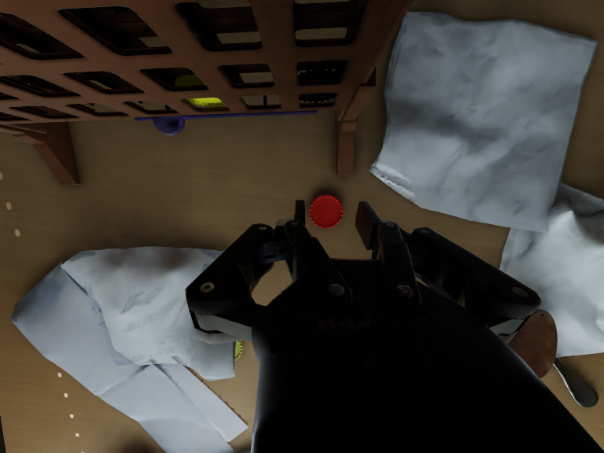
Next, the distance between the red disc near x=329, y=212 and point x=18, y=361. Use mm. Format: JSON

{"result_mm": 393}

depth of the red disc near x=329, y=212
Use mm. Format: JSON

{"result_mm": 207}

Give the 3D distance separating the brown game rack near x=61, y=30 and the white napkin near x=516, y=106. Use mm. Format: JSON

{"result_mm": 293}

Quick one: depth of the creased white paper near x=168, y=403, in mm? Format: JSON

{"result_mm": 250}

